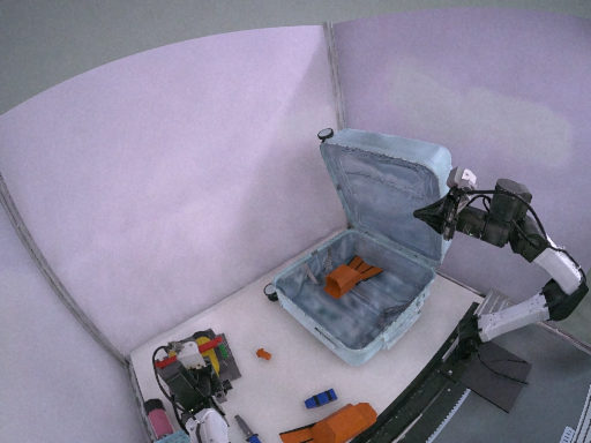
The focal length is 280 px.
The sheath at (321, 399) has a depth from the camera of 63.3 centimetres.
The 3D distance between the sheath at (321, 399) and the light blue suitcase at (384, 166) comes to 66.3 centimetres.
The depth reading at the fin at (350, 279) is 93.5 centimetres.
